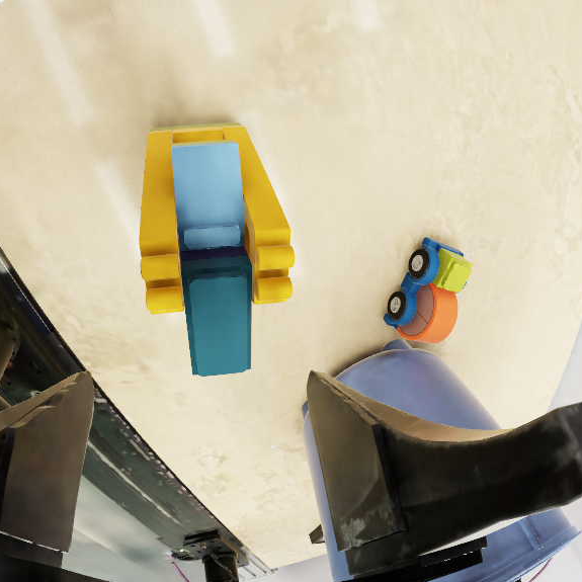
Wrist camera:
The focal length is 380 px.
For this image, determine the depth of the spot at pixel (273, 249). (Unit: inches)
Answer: Approximately 6.1 inches.
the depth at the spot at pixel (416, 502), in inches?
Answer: Close to 2.8 inches.
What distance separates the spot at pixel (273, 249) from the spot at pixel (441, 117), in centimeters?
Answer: That's roughly 24.1 centimeters.
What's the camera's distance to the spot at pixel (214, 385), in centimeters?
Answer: 38.3 centimeters or so.
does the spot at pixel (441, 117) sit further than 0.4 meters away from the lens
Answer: No.
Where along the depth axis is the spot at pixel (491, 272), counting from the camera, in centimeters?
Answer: The camera is 40.8 centimeters from the spot at pixel (491, 272).
